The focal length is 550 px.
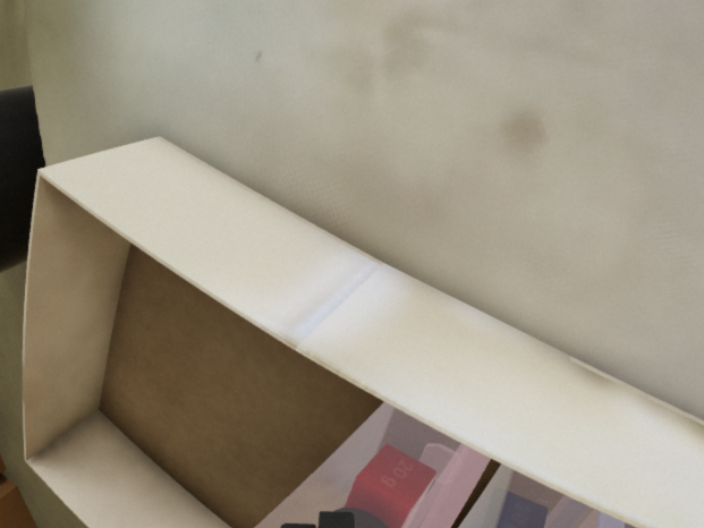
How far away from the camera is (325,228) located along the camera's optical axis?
19.6 centimetres

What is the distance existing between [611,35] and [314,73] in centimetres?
9.6

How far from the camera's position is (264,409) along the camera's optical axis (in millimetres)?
240

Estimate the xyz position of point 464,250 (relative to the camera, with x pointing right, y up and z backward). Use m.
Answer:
(0.036, 0.004, -0.177)

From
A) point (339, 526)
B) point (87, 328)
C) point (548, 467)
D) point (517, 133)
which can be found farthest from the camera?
point (87, 328)

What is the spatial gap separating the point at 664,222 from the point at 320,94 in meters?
0.118

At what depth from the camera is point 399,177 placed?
0.178 meters

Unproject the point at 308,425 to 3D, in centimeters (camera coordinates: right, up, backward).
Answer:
(-1.8, -7.0, -23.2)

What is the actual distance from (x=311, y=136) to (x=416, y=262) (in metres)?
0.056

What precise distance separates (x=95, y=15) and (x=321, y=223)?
138mm

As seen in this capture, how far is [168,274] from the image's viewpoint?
0.771 feet

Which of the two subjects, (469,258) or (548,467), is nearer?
(548,467)

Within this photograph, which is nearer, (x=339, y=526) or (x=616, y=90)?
(x=339, y=526)

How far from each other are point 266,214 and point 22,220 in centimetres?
21.8

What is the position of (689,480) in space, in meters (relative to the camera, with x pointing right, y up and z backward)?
(0.098, -0.066, -0.133)

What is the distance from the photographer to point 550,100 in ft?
0.488

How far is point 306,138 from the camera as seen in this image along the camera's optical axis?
0.186m

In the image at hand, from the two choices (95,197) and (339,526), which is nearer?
(339,526)

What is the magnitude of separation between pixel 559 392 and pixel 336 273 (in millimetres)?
78

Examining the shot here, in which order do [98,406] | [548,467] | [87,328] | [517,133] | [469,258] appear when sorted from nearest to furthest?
[548,467] → [517,133] → [469,258] → [87,328] → [98,406]

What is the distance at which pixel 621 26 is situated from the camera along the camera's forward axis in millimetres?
132

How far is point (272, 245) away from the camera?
17.6cm

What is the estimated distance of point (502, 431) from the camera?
0.134m
